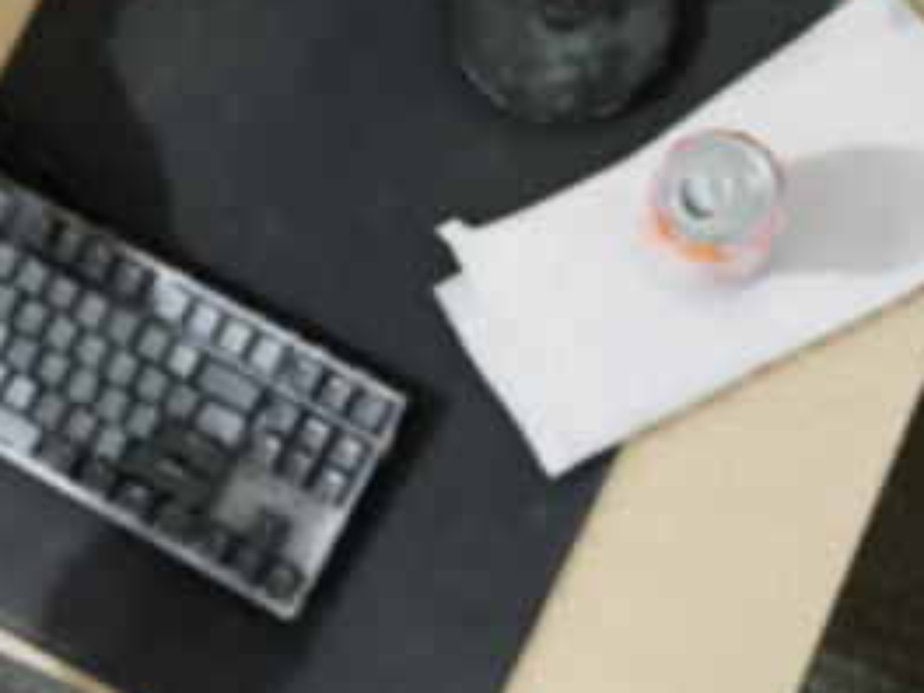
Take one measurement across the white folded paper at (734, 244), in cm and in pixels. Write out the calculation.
Real size ≈ 13.3 cm
Edge pixels: (670, 130), (793, 349)
Size in pixels = √((793 − 670)² + (349 − 130)²) = 251 px
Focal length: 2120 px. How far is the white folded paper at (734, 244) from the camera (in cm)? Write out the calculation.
Distance = focal length × real size / size in pixels = 2120 × 13.3 / 251 = 112.3 cm
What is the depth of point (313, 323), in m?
1.146
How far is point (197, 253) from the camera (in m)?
1.160
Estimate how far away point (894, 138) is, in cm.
111.5
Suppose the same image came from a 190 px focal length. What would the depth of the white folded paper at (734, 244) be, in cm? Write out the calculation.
Distance = focal length × real size / size in pixels = 190 × 13.3 / 251 = 10.1 cm
